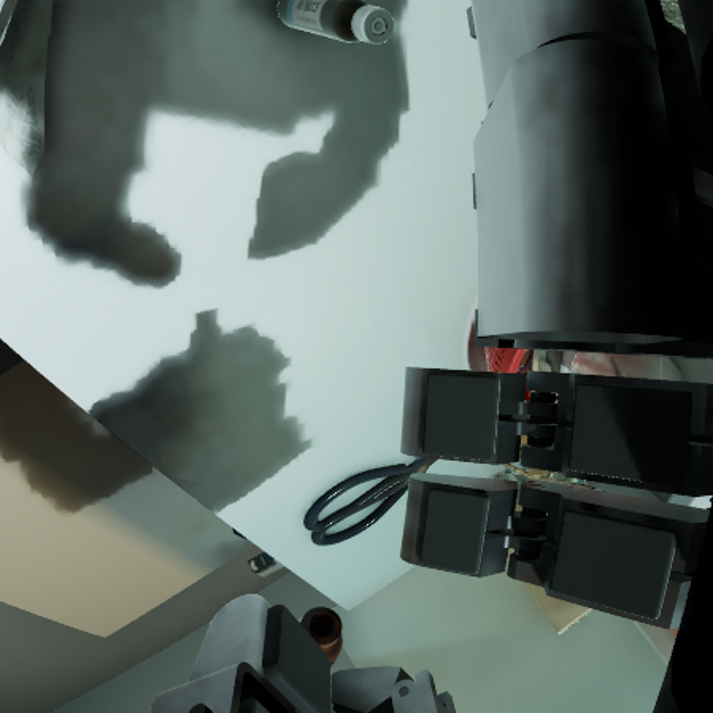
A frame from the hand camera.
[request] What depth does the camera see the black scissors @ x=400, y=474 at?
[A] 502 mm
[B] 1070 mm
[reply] [A] 502 mm
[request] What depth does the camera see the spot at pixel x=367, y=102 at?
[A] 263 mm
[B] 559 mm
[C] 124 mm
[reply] [A] 263 mm
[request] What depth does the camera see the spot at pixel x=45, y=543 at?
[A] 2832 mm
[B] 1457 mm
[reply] [B] 1457 mm
